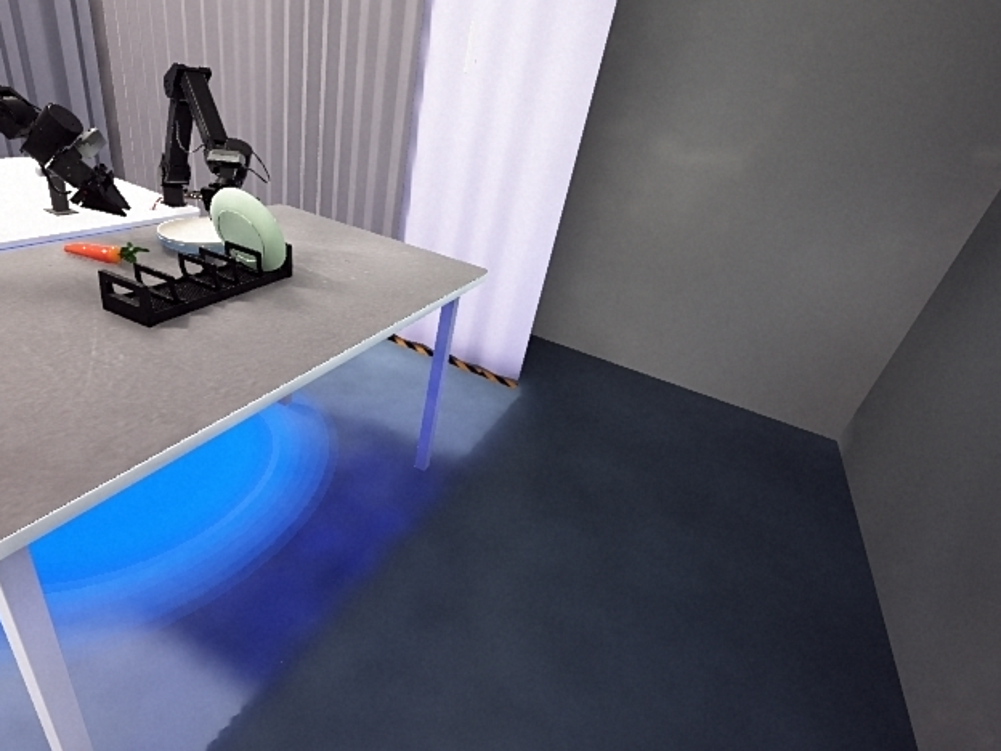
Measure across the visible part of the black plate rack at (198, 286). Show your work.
True span ~ 42.0 cm
Opposite edges: (102, 303), (291, 260)
Span in the image = sqrt((291 - 102)**2 + (303 - 260)**2) = 194 px
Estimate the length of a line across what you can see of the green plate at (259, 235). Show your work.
True span ~ 18.5 cm
Opposite edges: (211, 203), (285, 250)
Span in the image = sqrt((285 - 211)**2 + (250 - 203)**2) = 88 px
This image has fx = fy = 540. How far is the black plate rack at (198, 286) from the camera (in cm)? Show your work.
Depth = focal length * true span / span in the image = 540 * 42.0 / 194 = 116.9 cm
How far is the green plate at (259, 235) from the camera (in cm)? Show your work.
Depth = focal length * true span / span in the image = 540 * 18.5 / 88 = 113.5 cm
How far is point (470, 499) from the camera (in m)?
1.88
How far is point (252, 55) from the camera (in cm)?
254.4
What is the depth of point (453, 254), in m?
2.50
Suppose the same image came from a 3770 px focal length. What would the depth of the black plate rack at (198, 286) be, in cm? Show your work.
Depth = focal length * true span / span in the image = 3770 * 42.0 / 194 = 816.2 cm
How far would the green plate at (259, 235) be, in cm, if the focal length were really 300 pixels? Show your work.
Depth = focal length * true span / span in the image = 300 * 18.5 / 88 = 63.1 cm
